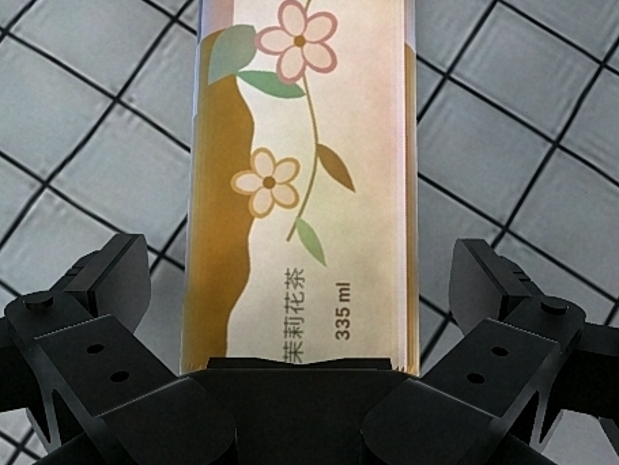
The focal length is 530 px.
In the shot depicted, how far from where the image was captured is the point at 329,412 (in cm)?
7.6

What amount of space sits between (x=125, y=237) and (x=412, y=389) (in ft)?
0.314

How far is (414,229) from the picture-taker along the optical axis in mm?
135

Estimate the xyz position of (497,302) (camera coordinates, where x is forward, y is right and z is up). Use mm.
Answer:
(115, 41, -15)

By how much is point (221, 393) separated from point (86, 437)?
1.9 centimetres

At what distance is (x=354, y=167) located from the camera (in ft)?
0.418

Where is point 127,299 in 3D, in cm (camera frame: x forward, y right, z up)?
(13.1, -4.5, -1.7)

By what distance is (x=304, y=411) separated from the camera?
0.251ft

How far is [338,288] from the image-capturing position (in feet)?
0.402

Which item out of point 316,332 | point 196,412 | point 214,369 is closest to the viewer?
point 196,412

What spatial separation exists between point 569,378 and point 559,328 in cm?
1.3

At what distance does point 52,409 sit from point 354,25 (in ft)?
0.351

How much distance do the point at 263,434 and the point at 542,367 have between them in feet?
0.141

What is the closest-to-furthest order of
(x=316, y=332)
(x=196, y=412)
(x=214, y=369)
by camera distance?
(x=196, y=412), (x=214, y=369), (x=316, y=332)

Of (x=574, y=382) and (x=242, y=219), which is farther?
(x=242, y=219)

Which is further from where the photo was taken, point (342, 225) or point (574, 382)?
point (342, 225)

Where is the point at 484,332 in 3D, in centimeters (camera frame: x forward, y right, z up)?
(8.6, 2.9, -1.6)

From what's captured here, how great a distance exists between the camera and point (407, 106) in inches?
5.39

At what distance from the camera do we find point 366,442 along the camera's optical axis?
59 millimetres

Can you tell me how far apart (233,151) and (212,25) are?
0.116 feet

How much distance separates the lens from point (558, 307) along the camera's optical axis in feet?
0.334

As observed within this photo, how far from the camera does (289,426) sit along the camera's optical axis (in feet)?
0.242

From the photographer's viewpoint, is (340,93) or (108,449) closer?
(108,449)
